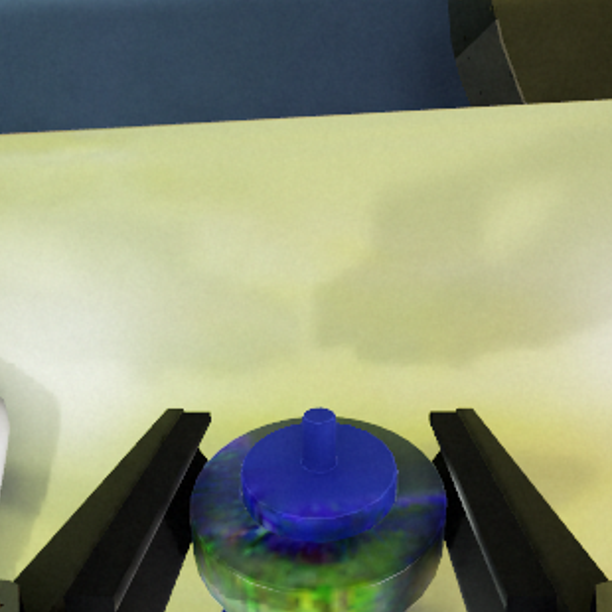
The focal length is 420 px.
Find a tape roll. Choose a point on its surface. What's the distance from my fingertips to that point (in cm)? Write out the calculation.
Where the fingertips would meet: pixel (320, 438), depth: about 12.4 cm
Tape roll: pixel (275, 530), depth: about 8.8 cm
Forward = object depth - fingertip depth = 8.8 - 12.4 = -3.6 cm
Right of the fingertips: about -0.9 cm
Down from the fingertips: about 0.9 cm
Straight-line distance = sqrt(forward^2 + right^2 + down^2) = sqrt((-3.6)^2 + (-0.9)^2 + 0.9^2) = 3.8 cm
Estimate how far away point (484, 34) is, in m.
0.517
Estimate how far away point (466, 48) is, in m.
0.580
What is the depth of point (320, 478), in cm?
9.7
